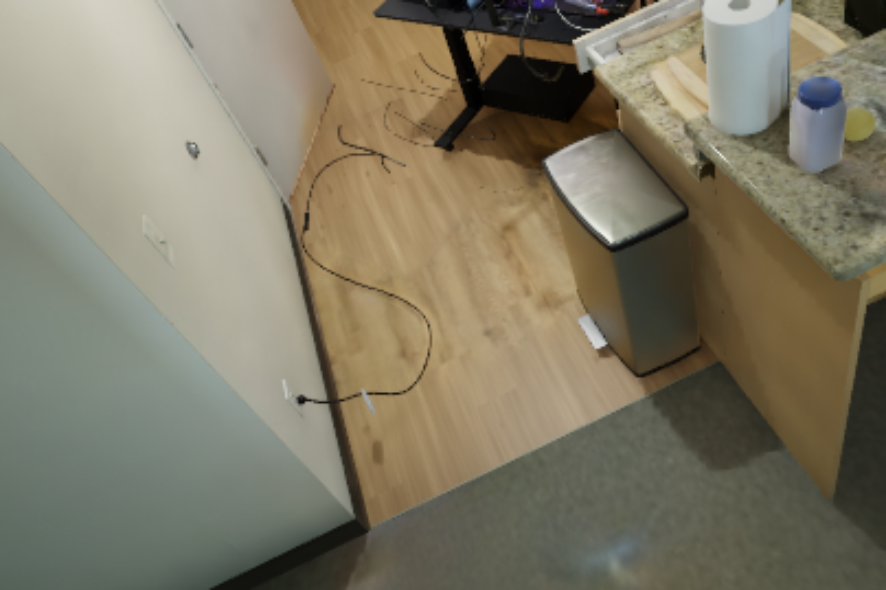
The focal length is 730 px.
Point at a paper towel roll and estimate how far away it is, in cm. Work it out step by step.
Pixel: (759, 60)
Edges: (706, 60), (789, 60)
Apparent size = 789 - 706 = 83 px
True size ~ 17.1 cm
Depth = focal length * true size / apparent size = 730 * 17.1 / 83 = 150.4 cm
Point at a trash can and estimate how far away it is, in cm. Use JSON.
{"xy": [621, 290], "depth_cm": 197.9}
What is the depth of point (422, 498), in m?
2.200
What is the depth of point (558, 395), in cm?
231.4
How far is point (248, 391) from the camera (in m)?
1.712
